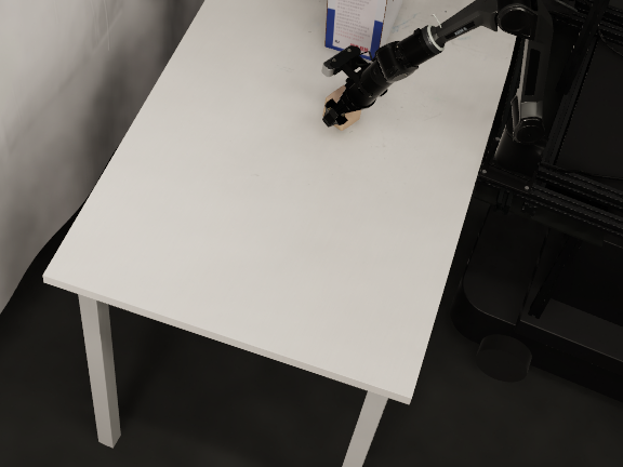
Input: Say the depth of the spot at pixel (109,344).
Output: That's 2.04 m.
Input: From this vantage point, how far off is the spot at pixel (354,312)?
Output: 1.80 m or so.
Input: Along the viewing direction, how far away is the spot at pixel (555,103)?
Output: 2.30 m, roughly.
